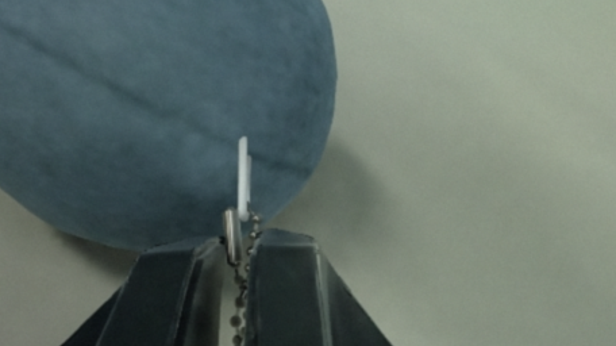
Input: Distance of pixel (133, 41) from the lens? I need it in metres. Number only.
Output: 0.094
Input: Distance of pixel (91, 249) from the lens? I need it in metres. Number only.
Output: 0.137
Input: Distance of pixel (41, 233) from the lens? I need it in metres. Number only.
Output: 0.136
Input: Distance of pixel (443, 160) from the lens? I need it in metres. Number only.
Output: 0.197
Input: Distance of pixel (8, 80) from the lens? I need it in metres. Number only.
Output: 0.094
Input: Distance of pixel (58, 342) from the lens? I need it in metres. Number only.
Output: 0.121
